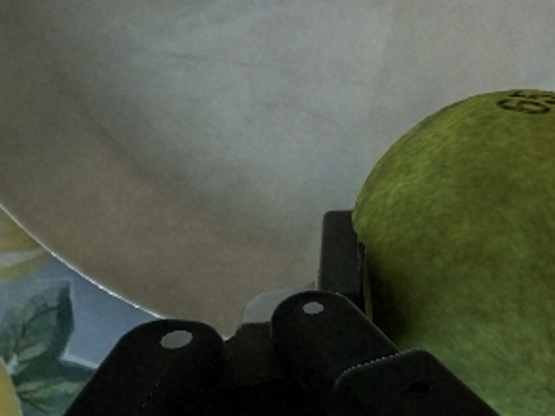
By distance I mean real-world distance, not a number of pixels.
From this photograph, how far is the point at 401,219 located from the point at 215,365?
1.62 inches

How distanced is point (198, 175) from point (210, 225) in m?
0.014

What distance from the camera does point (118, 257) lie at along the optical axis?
24.1 cm

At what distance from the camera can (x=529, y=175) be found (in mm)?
130

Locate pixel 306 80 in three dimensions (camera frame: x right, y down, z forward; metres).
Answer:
(0.008, -0.035, 0.236)

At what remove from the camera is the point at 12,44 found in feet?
0.753

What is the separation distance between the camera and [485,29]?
8.90 inches

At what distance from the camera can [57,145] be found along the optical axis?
23.7cm

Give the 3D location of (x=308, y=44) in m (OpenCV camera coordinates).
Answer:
(0.009, -0.044, 0.232)

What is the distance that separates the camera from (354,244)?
146mm

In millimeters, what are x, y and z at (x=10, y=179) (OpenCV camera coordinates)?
(-69, -8, 234)

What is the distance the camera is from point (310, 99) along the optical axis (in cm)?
23.7

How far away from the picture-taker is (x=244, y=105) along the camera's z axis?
0.239 m

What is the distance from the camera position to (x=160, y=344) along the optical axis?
0.383 ft

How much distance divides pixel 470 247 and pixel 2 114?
0.146m
